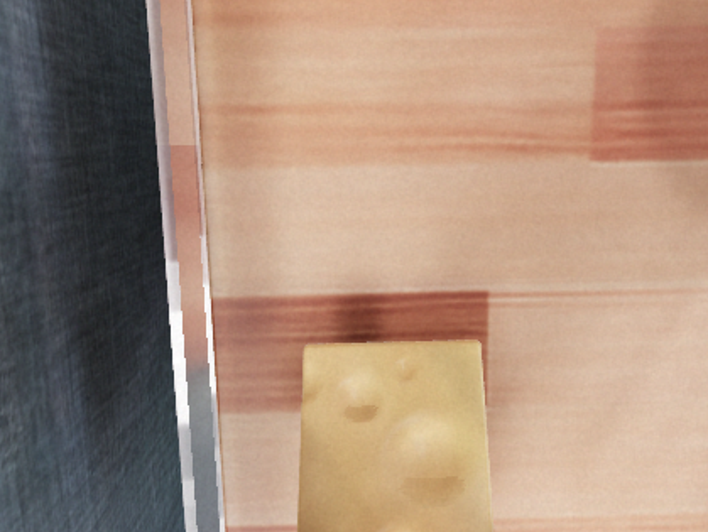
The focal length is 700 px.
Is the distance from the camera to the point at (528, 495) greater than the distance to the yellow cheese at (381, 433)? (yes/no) Yes.
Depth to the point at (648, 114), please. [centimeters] 16.2 centimeters or so.
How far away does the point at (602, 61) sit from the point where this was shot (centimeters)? The point at (602, 61) sits about 16.1 centimeters away.
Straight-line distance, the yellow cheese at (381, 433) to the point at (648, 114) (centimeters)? roughly 9.6 centimeters
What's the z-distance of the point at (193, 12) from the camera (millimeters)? Somewhere near 160 millimeters.
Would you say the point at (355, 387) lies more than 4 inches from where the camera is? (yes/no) Yes.
